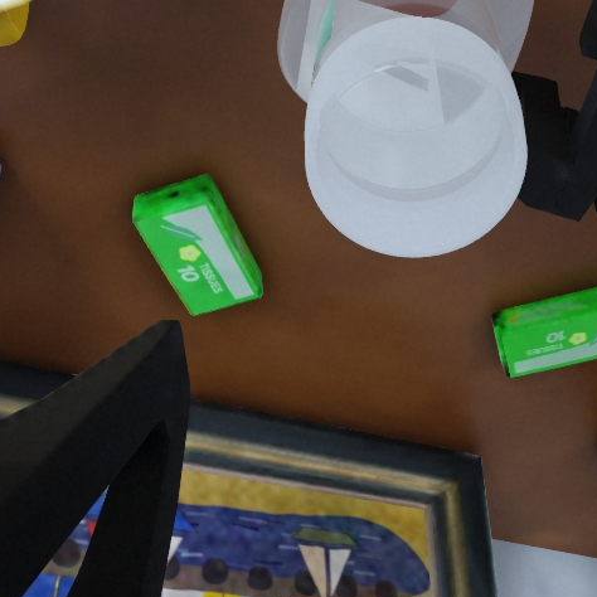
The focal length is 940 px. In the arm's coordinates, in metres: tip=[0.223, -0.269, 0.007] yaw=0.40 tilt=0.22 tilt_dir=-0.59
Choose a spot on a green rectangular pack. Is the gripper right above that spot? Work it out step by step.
Green rectangular pack: pixel (193, 213)
Going straight down, the gripper lands at: (383, 131)
Offset right in the picture ≈ -0.071 m
Offset up in the picture ≈ -0.221 m
Picture right, in the arm's axes = (cos(yaw), sin(yaw)) = (cos(0.40), sin(0.40)) = (0.921, 0.389)
Picture up, in the arm's axes = (-sin(yaw), cos(yaw)) = (-0.389, 0.921)
Move = offset right × picture right + offset up × picture up = -0.071 × (0.921, 0.389) + (-0.221) × (-0.389, 0.921) = (0.021, -0.231) m
Goal = tip + move = (0.223, -0.269) + (0.021, -0.231) = (0.244, -0.500) m
Distance to move = √(0.021² + (-0.231)²) = 0.232 m
Lined up (within 0.02 m)? 0.232 ≥ 0.02, so no
